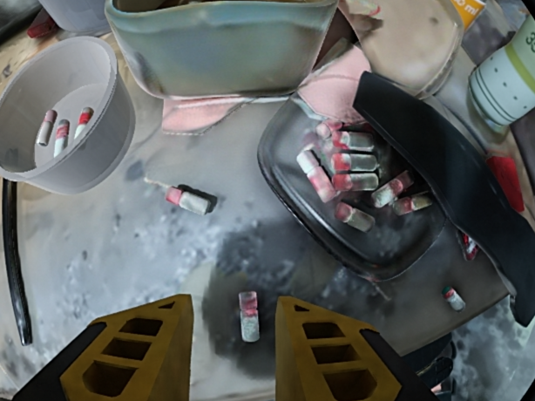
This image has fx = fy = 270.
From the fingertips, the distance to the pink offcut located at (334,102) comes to 11.0 cm.
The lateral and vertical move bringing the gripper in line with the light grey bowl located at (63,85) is 12.3 cm to the left and 8.6 cm up.
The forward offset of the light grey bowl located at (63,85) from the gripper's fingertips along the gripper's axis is 10.0 cm.
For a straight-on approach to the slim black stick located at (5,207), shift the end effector 15.8 cm to the left and 1.7 cm up.
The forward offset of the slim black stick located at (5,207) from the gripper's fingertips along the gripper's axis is 4.9 cm.
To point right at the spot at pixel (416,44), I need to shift 10.4 cm to the right and 11.1 cm up.
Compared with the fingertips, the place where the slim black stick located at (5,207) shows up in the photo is higher.
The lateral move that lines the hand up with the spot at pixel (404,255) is 8.8 cm to the right.
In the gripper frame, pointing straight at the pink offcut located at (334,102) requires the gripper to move up.
